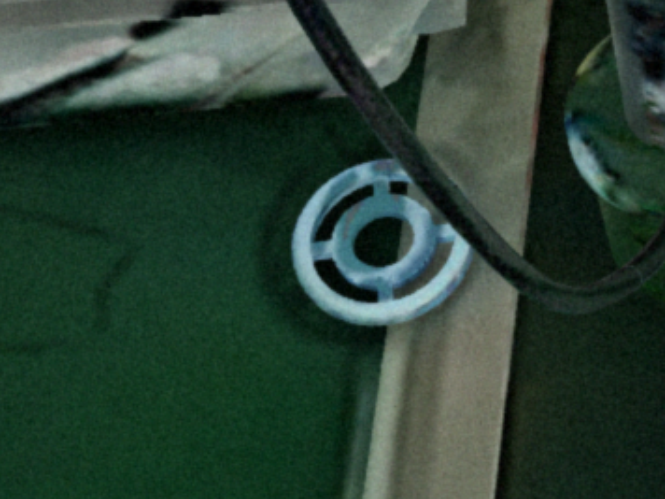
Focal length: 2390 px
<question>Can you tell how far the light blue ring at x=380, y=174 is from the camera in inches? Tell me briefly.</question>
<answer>Estimated at 26.5in.</answer>
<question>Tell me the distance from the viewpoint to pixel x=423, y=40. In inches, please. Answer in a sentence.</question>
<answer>I'd estimate 27.9in.</answer>
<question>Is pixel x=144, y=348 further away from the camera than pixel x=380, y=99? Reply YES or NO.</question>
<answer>YES</answer>
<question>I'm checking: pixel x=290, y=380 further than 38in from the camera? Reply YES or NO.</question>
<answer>NO</answer>
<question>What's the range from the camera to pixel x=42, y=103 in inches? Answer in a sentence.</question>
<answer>That's 27.8in.</answer>
